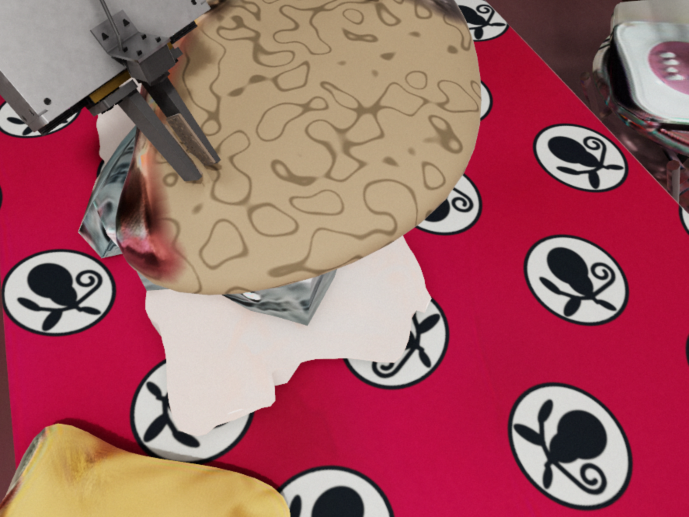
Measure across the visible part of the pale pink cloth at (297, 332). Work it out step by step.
Physical span ~ 28.7 cm
Edges: (166, 365), (430, 299)
Span in pixels = sqrt((430 - 166)**2 + (365 - 299)**2) = 272 px
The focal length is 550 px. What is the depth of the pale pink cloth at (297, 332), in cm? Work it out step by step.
Distance from the camera = focal length * physical span / span in pixels = 550 * 28.7 / 272 = 58.0 cm
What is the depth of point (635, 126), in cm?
89.8
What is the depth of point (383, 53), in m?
0.53
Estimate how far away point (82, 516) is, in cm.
45.0
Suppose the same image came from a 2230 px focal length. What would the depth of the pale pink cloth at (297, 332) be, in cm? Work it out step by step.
Distance from the camera = focal length * physical span / span in pixels = 2230 * 28.7 / 272 = 235.3 cm
